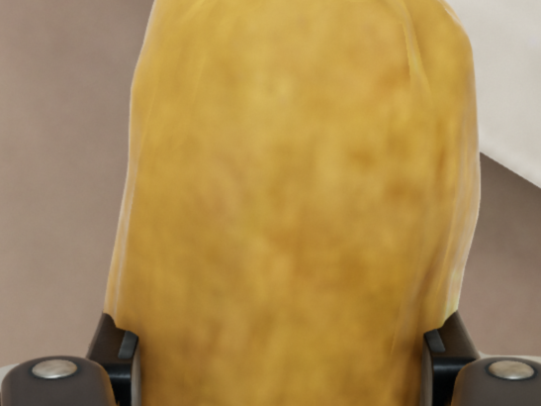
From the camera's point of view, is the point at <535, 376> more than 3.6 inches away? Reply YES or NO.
YES
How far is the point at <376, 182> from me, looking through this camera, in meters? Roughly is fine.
I'd estimate 0.14 meters.
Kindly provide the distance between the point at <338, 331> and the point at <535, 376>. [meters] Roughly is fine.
Looks like 0.02 meters.
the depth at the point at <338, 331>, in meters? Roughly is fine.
The depth is 0.14 meters.
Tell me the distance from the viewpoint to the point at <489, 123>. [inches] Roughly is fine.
Close to 10 inches.
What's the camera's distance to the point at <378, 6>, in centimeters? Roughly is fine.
Roughly 14 centimeters.
